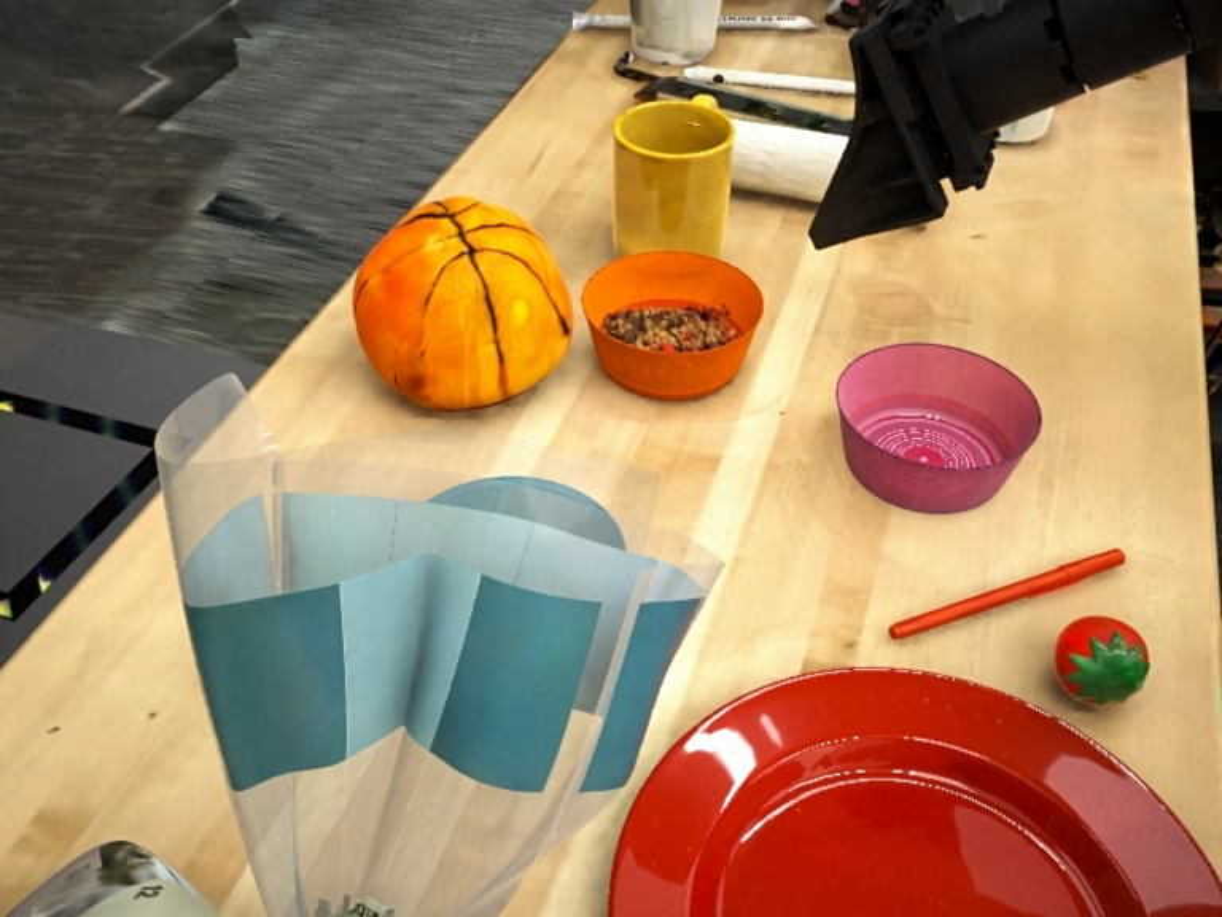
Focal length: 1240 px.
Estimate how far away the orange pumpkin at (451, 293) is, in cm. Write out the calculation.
Actual size ~ 13.0 cm
Edge pixels: (402, 219), (519, 396)
Apparent size = sqrt((519 - 402)**2 + (396 - 219)**2) = 212 px
Depth = focal length * actual size / apparent size = 1240 * 13.0 / 212 = 76.0 cm
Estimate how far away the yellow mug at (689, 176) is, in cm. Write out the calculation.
Actual size ~ 8.4 cm
Edge pixels: (612, 176), (731, 176)
Apparent size = 731 - 612 = 119 px
Depth = focal length * actual size / apparent size = 1240 * 8.4 / 119 = 87.5 cm
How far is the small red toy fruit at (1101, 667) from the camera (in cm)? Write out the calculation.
Actual size ~ 4.3 cm
Edge pixels: (1101, 616), (1101, 706)
Apparent size = 706 - 616 = 90 px
Depth = focal length * actual size / apparent size = 1240 * 4.3 / 90 = 59.2 cm
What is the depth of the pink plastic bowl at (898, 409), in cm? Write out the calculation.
Actual size ~ 11.8 cm
Edge pixels: (840, 428), (1040, 428)
Apparent size = 1040 - 840 = 200 px
Depth = focal length * actual size / apparent size = 1240 * 11.8 / 200 = 73.2 cm
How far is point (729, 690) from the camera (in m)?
0.63
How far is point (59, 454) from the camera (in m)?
2.26
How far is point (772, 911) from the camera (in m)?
0.53
